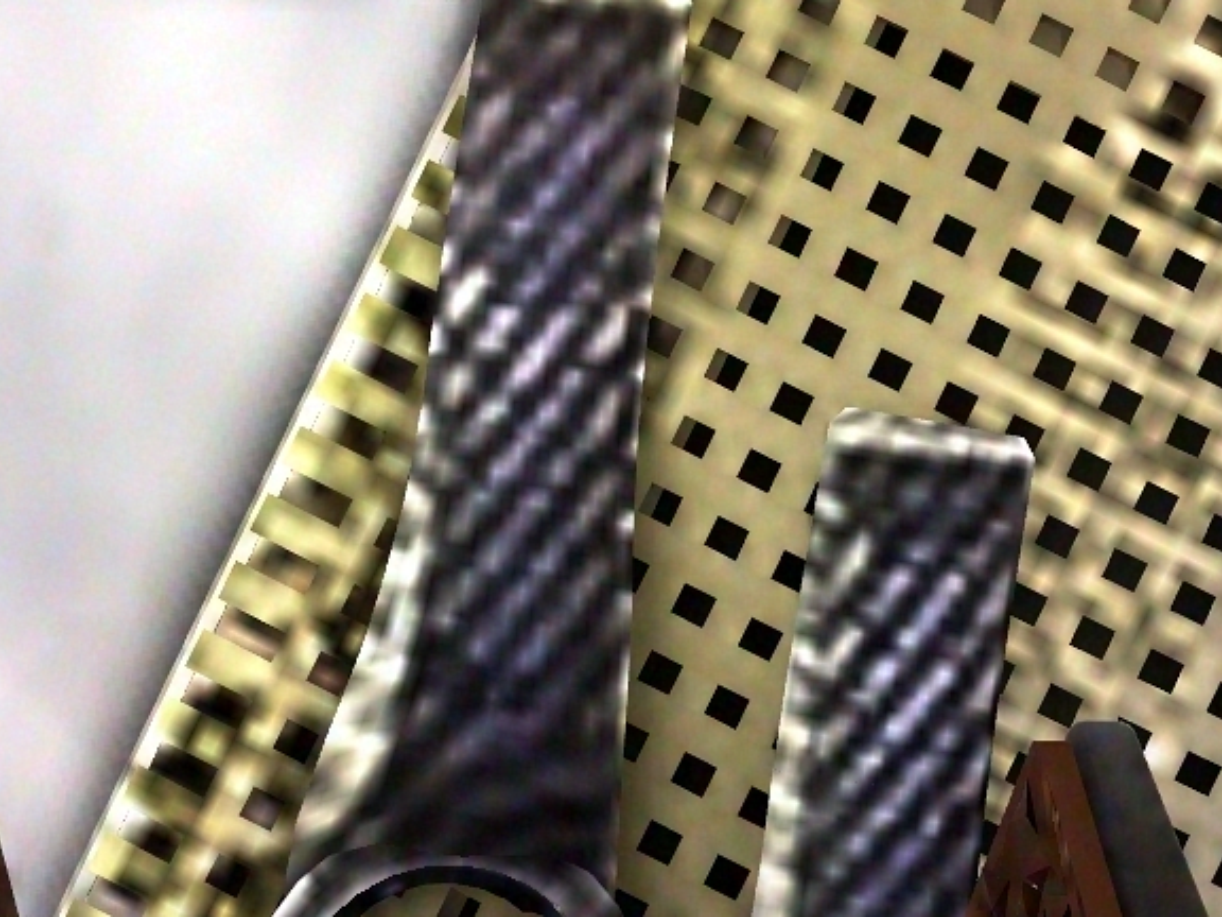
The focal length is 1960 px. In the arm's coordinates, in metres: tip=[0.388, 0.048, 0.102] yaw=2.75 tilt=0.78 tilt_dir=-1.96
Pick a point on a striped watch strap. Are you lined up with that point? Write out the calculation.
Striped watch strap: pixel (917, 608)
Where the gripper would land if lowered vertically: (473, 746)
Offset right in the image ~ 0.043 m
Offset up in the image ~ 0.012 m
Image right, in the arm's axes = (cos(yaw), sin(yaw)) = (cos(2.75), sin(2.75)) = (-0.924, 0.382)
Image up, in the arm's axes = (-sin(yaw), cos(yaw)) = (-0.382, -0.924)
Move = offset right * image right + offset up * image up = 0.043 * (-0.924, 0.382) + 0.012 * (-0.382, -0.924) = (-0.044, 0.005) m
Goal = tip + move = (0.388, 0.048) + (-0.044, 0.005) = (0.344, 0.053) m
Distance to move = sqrt((-0.044)**2 + 0.005**2) = 0.044 m
Lined up (within 0.02 m)? 0.044 >= 0.02, so no
